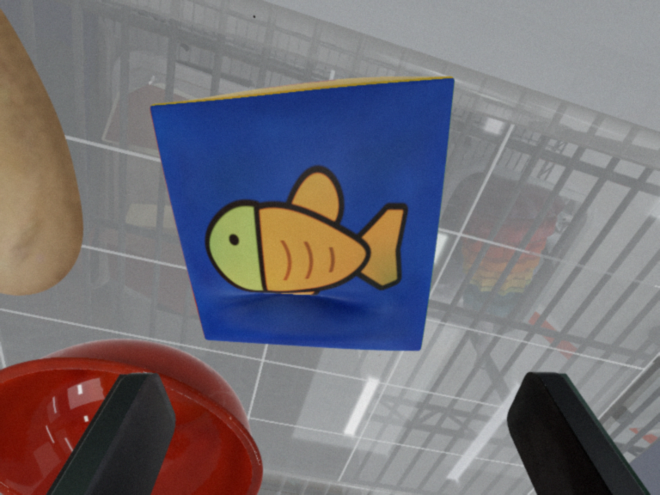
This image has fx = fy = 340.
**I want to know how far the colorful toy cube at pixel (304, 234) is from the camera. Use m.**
Its depth is about 0.090 meters.

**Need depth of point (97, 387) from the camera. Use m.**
The camera is 0.230 meters from point (97, 387).

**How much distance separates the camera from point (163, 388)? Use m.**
Close to 0.082 meters.

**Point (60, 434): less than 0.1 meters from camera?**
Nope.

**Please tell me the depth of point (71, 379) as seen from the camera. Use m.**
I'd estimate 0.217 meters.

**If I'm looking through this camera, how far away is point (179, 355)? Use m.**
About 0.187 meters.

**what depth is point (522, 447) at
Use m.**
It's roughly 0.081 meters from the lens.

